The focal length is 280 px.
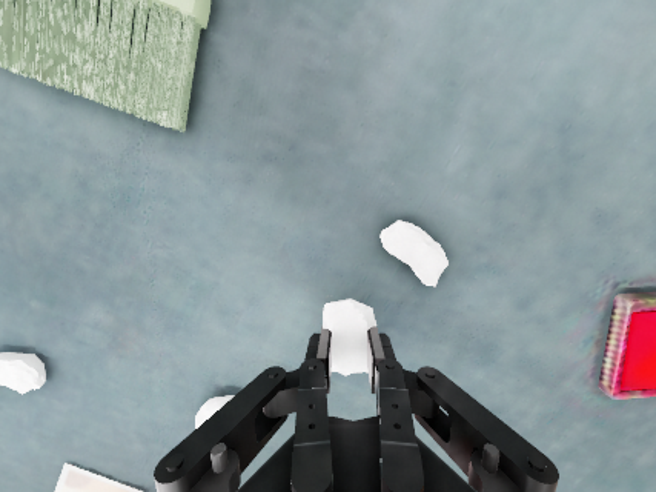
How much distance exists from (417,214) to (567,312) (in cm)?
14.2

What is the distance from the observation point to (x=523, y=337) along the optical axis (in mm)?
209

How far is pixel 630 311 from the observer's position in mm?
185

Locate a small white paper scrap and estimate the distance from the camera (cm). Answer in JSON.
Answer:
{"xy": [6, 368], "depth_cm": 22.6}

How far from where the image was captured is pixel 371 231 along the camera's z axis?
197 millimetres

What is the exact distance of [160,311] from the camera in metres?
0.22

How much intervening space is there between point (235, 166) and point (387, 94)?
0.364ft

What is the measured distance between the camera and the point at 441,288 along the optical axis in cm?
20.3

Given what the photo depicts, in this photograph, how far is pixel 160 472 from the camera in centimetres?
9.1

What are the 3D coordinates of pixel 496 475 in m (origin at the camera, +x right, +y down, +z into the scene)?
(0.058, 0.078, 0.091)

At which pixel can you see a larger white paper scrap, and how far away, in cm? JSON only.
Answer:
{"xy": [346, 348], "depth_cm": 17.3}

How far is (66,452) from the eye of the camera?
0.862 feet

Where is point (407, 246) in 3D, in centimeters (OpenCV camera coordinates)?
(5.4, 0.0, 18.2)

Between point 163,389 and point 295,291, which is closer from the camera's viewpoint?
point 295,291

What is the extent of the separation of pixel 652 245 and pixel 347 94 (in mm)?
240

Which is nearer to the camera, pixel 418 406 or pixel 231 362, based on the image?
pixel 418 406

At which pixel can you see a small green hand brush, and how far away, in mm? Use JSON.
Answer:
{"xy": [165, 80], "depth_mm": 172}

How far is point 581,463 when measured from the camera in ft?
0.77

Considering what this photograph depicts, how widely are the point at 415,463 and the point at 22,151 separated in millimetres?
291

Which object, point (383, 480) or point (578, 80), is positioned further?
point (578, 80)
